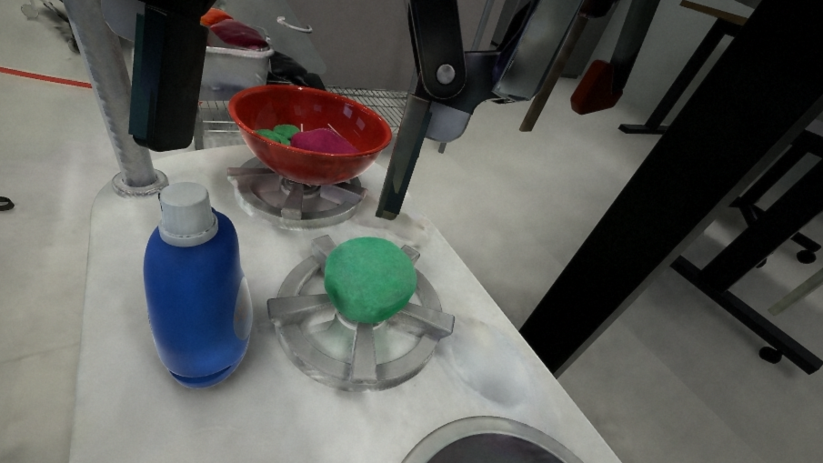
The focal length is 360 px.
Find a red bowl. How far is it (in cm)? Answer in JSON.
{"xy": [312, 105], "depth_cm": 43.0}
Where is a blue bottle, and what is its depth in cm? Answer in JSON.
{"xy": [206, 321], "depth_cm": 18.8}
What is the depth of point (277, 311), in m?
0.25
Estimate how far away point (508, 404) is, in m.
0.27
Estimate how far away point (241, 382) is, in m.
0.23
